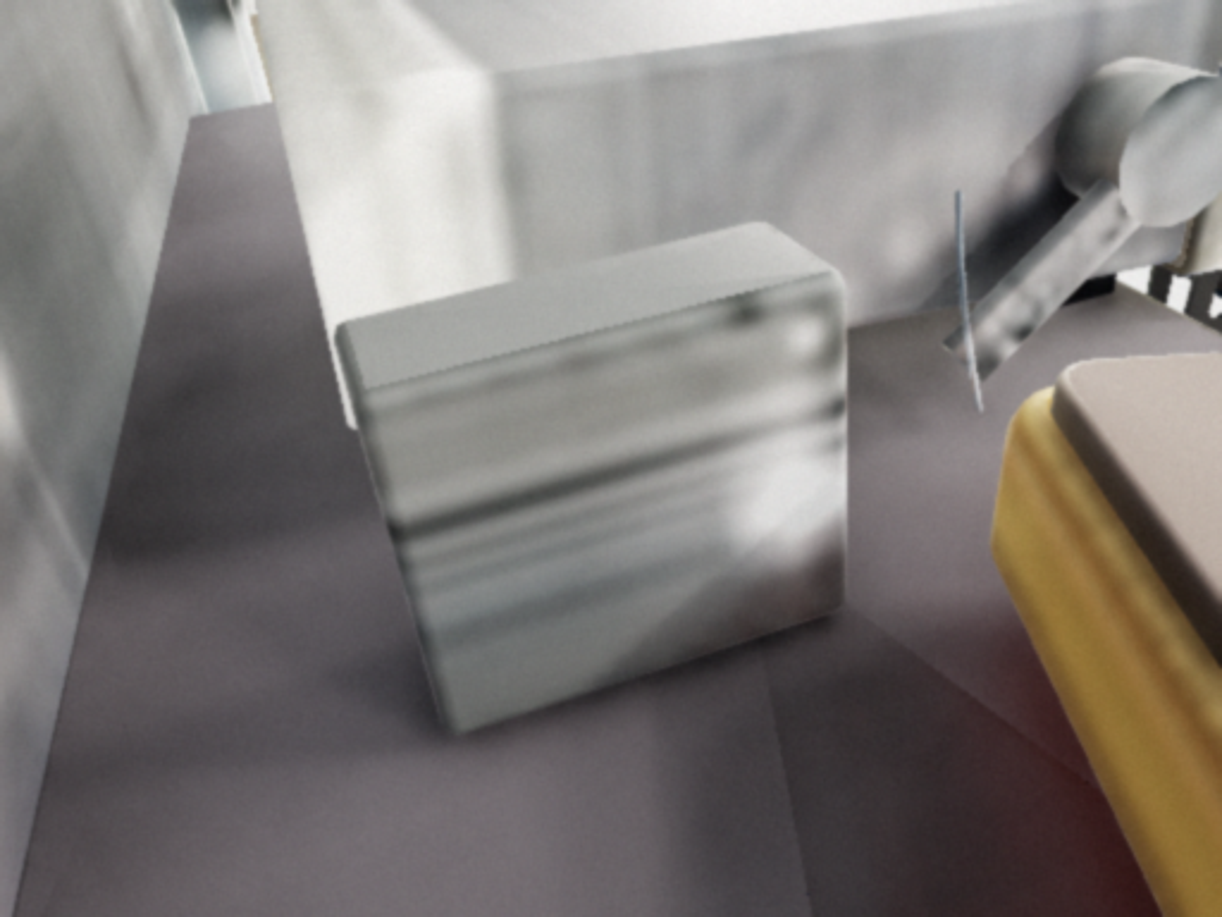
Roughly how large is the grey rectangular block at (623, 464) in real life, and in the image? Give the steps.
Actual size ≈ 8.8 cm
Edge pixels: (387, 532), (847, 400)
Apparent size = √((847 - 387)² + (532 - 400)²) = 479 px
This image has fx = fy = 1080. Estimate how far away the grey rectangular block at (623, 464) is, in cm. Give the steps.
Depth = focal length × actual size / apparent size = 1080 × 8.8 / 479 = 19.8 cm
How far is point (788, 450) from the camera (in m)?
0.205
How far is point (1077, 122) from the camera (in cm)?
27.5
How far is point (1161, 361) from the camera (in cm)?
19.1
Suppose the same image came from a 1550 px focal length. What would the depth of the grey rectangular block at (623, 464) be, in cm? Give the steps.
Depth = focal length × actual size / apparent size = 1550 × 8.8 / 479 = 28.5 cm
